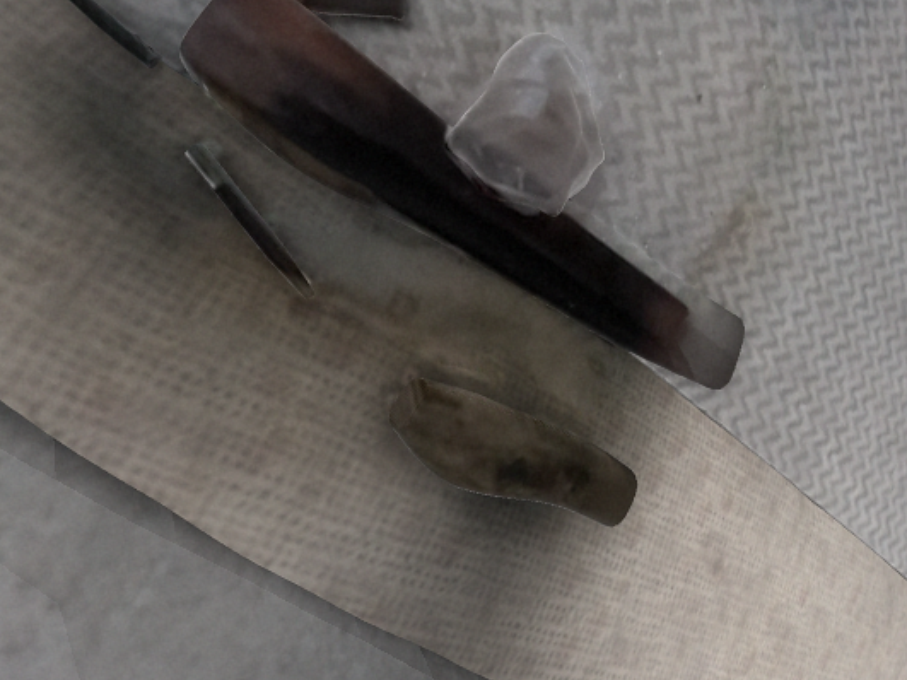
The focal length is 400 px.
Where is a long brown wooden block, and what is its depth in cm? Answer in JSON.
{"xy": [380, 164], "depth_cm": 17.8}
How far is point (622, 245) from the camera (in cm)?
23.8
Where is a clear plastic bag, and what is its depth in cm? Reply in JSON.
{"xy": [501, 135], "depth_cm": 17.3}
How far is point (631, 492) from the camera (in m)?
0.204
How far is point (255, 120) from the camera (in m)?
0.161
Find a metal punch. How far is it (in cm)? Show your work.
Location: (272, 241)
Endpoints: (192, 147), (310, 295)
Apparent size = √((310 − 192)² + (295 − 147)²) = 189 px
True size ≈ 7.3 cm
Distance = focal length × true size / apparent size = 400 × 7.3 / 189 = 15.4 cm
